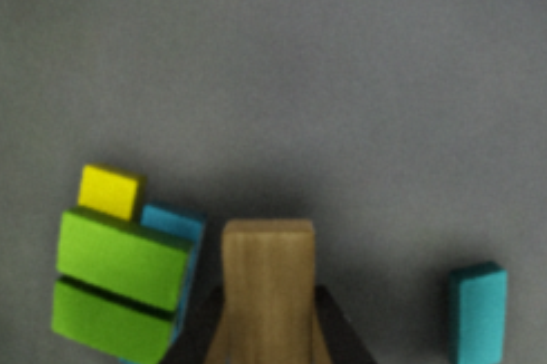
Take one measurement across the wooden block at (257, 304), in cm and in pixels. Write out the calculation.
Actual size ≈ 2.6 cm
Opposite edges: (225, 304), (314, 304)
Apparent size = 314 − 225 = 89 px
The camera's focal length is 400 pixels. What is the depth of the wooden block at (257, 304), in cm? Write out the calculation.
Distance = focal length × actual size ÷ apparent size = 400 × 2.6 ÷ 89 = 11.7 cm
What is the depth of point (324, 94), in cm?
17.1
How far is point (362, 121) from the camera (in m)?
0.172
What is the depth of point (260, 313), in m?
0.114
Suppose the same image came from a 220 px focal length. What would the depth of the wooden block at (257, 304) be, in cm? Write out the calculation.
Distance = focal length × actual size ÷ apparent size = 220 × 2.6 ÷ 89 = 6.4 cm
